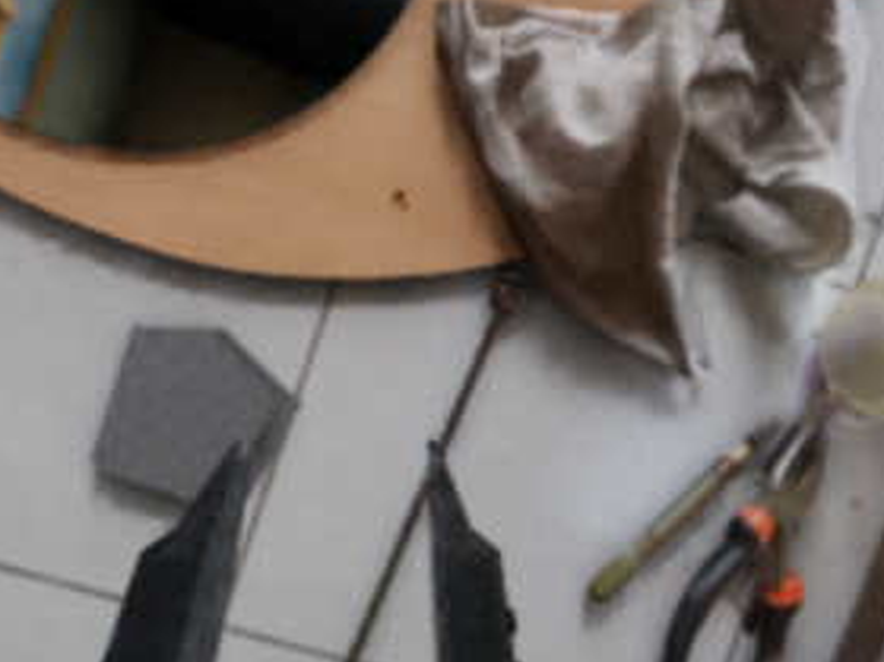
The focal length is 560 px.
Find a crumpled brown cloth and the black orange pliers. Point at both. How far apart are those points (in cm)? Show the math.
Crumpled brown cloth: pixel (600, 96), depth ≈ 28.9 cm
Black orange pliers: pixel (752, 524), depth ≈ 32.8 cm
Difference across the image ≈ 25.4 cm
Depth difference = 32.8 - 28.9 = 3.9 cm
Distance = √(difference across the image² + depth difference²) = √(25.4² + 3.9²) = 25.7 cm
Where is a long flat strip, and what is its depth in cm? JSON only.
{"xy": [857, 644], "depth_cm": 35.4}
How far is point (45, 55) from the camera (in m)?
0.278
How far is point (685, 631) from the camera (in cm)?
32.7
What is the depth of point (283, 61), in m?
0.290
